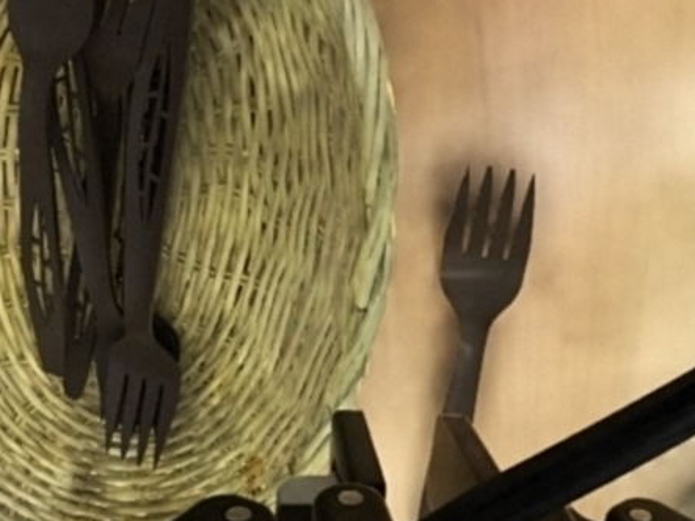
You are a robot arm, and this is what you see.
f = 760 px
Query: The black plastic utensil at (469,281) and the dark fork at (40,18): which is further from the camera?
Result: The black plastic utensil, I'd say.
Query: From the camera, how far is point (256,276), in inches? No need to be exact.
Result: Somewhere near 9 inches.
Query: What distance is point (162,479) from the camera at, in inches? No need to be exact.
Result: Depth: 10 inches.
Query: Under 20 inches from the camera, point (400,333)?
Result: yes
